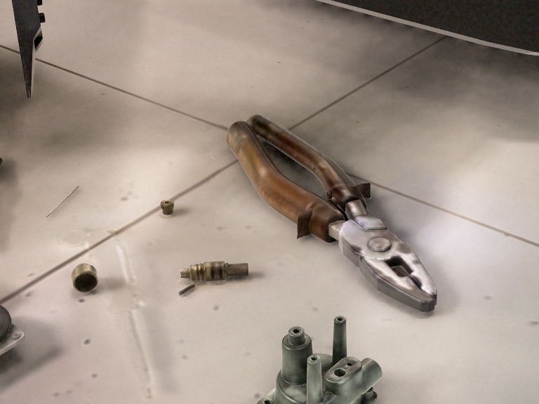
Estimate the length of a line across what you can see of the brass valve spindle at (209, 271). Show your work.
Real span ≈ 3.5 cm
Edge pixels: (181, 273), (248, 269)
Span in pixels = √((248 - 181)² + (273 - 269)²) = 67 px
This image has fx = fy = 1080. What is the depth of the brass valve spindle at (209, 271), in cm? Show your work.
Distance = focal length · real span / span in pixels = 1080 · 3.5 / 67 = 56.4 cm
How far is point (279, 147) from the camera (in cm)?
66.0
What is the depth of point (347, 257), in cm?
56.6
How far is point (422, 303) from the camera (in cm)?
52.2
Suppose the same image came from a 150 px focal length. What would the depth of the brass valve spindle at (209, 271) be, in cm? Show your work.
Distance = focal length · real span / span in pixels = 150 · 3.5 / 67 = 7.8 cm
